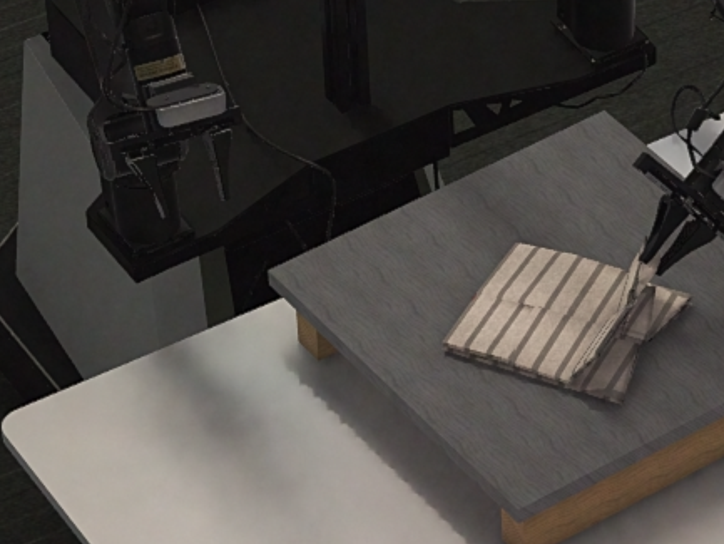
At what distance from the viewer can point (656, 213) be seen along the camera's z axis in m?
4.633

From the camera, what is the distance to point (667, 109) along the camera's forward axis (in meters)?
6.091

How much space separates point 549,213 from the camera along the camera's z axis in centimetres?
464.0

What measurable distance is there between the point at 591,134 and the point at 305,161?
1.066ft

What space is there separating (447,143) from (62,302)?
746 mm

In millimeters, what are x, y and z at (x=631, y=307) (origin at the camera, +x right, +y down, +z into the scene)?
(282, 37, 4420)

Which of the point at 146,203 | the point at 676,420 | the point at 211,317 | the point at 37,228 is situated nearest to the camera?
the point at 676,420

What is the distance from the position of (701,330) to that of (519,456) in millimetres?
271

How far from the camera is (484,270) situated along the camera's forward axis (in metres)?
4.574

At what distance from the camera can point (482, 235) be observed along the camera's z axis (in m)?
4.618

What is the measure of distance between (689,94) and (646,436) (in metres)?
1.808

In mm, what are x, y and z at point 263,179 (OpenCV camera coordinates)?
(-112, -104, 4801)

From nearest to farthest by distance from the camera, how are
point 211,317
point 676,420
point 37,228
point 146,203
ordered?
point 676,420
point 146,203
point 211,317
point 37,228

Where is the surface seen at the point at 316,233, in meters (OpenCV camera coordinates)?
(-0.055, -0.047, 5.155)

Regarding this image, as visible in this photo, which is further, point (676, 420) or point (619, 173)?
point (619, 173)

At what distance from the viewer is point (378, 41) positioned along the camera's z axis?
498.2 centimetres

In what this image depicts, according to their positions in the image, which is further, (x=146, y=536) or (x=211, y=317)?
(x=211, y=317)

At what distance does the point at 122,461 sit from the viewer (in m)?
4.520

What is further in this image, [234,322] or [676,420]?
[234,322]

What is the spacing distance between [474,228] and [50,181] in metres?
0.936

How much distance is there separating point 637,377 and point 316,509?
0.365 metres

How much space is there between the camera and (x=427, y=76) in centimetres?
492.9

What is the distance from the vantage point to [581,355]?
4436 mm
